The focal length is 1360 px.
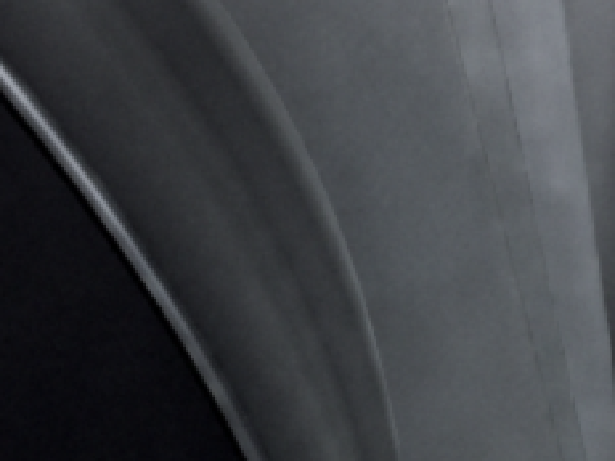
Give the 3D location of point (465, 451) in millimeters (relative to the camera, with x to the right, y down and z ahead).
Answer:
(24, 34, 209)

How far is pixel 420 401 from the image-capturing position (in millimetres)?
207

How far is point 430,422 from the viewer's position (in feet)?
0.681

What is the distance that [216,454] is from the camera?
0.677 ft

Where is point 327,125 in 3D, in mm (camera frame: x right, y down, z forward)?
(3, -15, 195)

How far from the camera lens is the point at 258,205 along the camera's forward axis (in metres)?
0.126

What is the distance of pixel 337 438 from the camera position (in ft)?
0.394

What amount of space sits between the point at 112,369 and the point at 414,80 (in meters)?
0.062

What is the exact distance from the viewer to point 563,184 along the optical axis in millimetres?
196

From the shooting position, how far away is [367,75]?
19.3cm

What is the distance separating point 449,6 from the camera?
190 mm

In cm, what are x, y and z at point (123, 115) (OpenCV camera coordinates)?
(-1.3, -0.8, 10.0)

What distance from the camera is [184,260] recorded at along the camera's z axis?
0.096 metres
